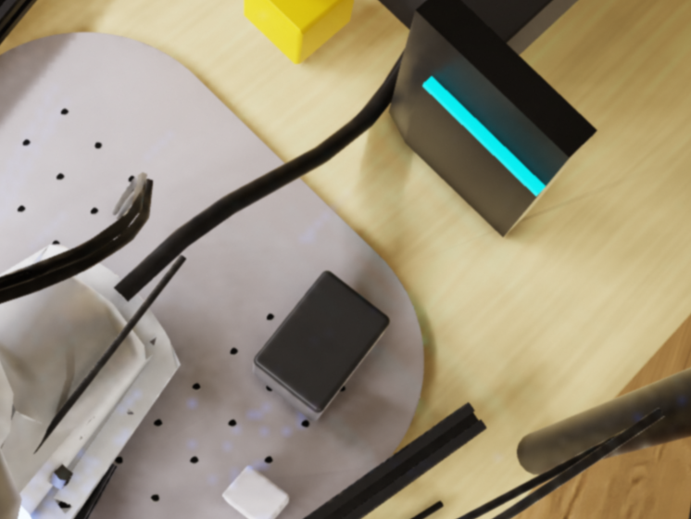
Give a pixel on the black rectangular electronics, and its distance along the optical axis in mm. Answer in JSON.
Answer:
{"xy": [484, 155], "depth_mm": 775}

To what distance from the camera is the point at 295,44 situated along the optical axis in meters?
0.845

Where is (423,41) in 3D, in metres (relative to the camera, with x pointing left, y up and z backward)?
(-0.056, 0.156, -0.722)

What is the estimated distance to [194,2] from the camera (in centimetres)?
88.9

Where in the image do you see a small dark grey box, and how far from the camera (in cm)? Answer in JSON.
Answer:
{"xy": [327, 358], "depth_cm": 75.0}

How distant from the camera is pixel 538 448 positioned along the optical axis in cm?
75.0

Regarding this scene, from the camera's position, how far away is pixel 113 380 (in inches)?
26.91

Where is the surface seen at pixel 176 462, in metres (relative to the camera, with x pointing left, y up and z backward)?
(0.130, -0.157, -0.772)

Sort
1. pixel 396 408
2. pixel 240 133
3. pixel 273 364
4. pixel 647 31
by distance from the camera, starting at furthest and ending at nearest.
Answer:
pixel 647 31 → pixel 240 133 → pixel 396 408 → pixel 273 364

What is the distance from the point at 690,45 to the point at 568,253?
0.241m

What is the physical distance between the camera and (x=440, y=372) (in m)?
0.819

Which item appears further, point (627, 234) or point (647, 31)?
point (647, 31)

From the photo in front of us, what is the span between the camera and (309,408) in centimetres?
74.5

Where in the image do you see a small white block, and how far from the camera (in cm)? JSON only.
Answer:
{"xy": [243, 492], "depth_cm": 72.4}

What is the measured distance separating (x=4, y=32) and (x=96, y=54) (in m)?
0.076

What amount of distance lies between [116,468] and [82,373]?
5.06 inches

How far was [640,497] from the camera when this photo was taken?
1.717 meters

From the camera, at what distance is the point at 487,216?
84.9 centimetres

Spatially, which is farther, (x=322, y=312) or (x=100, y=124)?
(x=100, y=124)

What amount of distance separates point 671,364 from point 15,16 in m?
1.334
